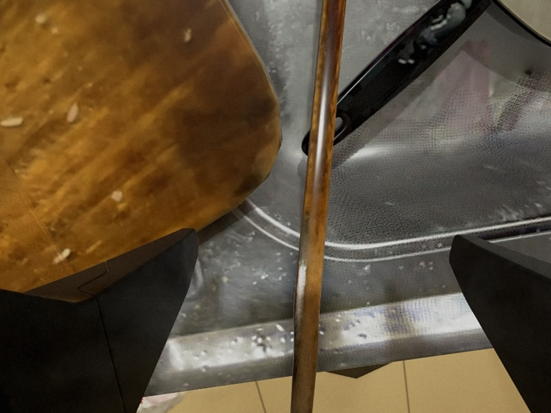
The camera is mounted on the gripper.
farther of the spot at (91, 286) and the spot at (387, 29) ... spot at (387, 29)
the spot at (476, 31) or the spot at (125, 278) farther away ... spot at (476, 31)
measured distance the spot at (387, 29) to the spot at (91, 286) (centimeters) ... 27
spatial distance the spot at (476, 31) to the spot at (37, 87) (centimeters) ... 28
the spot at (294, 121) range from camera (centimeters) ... 27
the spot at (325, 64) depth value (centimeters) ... 18
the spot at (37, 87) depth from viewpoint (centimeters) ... 14
